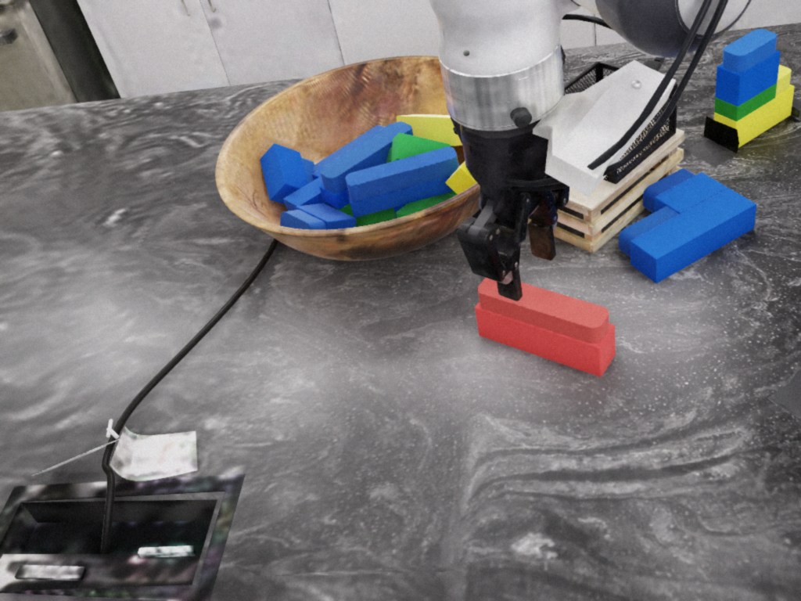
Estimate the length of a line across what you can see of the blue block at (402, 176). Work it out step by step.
Actual size ≈ 4.8 cm
Edge pixels: (398, 159), (409, 202)
Apparent size = √((409 - 398)² + (202 - 159)²) = 44 px
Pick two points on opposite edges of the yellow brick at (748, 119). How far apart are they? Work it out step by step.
Actual size ≈ 10.7 cm
Edge pixels: (715, 143), (794, 87)
Apparent size = √((794 - 715)² + (143 - 87)²) = 97 px
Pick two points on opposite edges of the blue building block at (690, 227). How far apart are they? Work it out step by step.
Actual size ≈ 13.3 cm
Edge pixels: (630, 261), (744, 197)
Apparent size = √((744 - 630)² + (261 - 197)²) = 131 px
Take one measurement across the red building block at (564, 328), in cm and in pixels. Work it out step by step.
Actual size ≈ 13.0 cm
Edge pixels: (479, 300), (615, 346)
Apparent size = √((615 - 479)² + (346 - 300)²) = 144 px
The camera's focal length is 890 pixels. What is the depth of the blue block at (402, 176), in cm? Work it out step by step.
Depth = focal length × actual size / apparent size = 890 × 4.8 / 44 = 97.1 cm
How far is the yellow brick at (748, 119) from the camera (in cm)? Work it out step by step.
Depth = focal length × actual size / apparent size = 890 × 10.7 / 97 = 98.2 cm
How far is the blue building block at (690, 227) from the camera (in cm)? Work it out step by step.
Depth = focal length × actual size / apparent size = 890 × 13.3 / 131 = 90.4 cm
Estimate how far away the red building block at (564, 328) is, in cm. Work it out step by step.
Depth = focal length × actual size / apparent size = 890 × 13.0 / 144 = 80.3 cm
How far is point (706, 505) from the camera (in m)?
0.69
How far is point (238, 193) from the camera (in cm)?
99.5
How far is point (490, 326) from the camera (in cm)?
84.4
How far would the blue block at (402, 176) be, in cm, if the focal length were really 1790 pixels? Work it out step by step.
Depth = focal length × actual size / apparent size = 1790 × 4.8 / 44 = 195.3 cm
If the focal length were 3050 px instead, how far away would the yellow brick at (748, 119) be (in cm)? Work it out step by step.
Depth = focal length × actual size / apparent size = 3050 × 10.7 / 97 = 336.4 cm
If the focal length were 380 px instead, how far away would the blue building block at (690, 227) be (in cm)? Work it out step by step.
Depth = focal length × actual size / apparent size = 380 × 13.3 / 131 = 38.6 cm
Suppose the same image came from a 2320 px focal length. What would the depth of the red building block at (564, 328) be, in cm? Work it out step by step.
Depth = focal length × actual size / apparent size = 2320 × 13.0 / 144 = 209.4 cm
